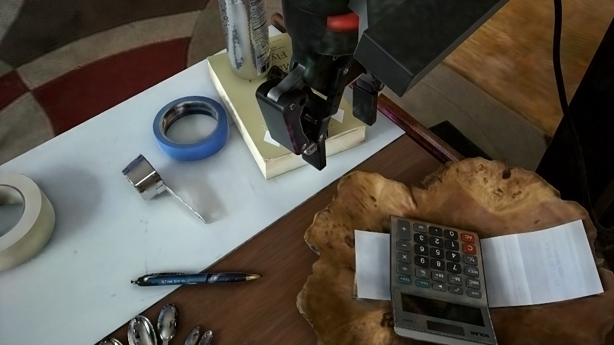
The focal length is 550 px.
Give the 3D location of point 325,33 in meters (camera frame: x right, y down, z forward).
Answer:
(0.012, -0.085, 0.339)

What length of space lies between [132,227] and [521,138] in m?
0.904

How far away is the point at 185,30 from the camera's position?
1.490 metres

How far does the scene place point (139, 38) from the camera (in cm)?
147.8

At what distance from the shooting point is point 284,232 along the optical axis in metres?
0.640

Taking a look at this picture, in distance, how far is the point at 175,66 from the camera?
140.6 cm

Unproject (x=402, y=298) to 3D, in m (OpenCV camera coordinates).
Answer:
(0.091, 0.120, 0.528)

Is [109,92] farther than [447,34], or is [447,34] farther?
[109,92]

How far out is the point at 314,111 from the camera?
405 mm

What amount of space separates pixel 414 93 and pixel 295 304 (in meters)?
0.850

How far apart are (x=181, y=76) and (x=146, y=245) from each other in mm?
279

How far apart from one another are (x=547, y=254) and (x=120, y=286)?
45.6cm

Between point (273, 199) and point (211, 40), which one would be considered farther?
point (211, 40)

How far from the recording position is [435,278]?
54.9cm

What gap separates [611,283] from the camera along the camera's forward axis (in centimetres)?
53.6

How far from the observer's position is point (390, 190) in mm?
617

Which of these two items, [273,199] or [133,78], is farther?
[133,78]
